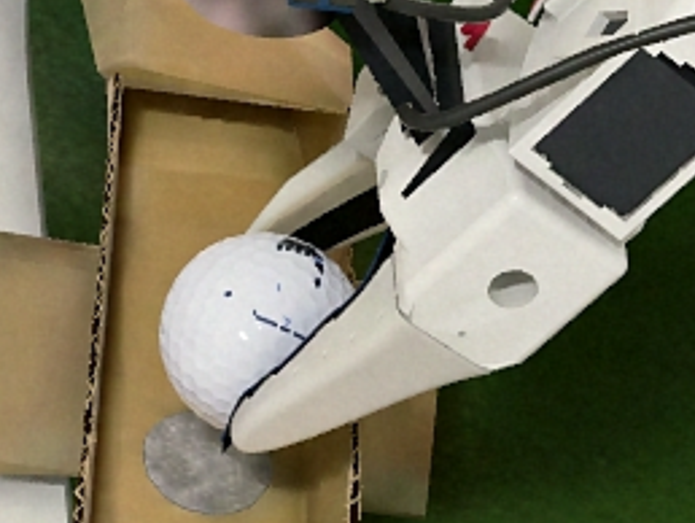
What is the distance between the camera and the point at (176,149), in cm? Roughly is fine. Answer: 117
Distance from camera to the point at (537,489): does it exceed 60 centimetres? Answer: yep
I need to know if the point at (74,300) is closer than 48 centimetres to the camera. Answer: nope
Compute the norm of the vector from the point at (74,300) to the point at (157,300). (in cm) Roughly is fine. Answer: 2
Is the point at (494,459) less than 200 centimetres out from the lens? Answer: yep
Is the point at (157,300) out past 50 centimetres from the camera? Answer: yep
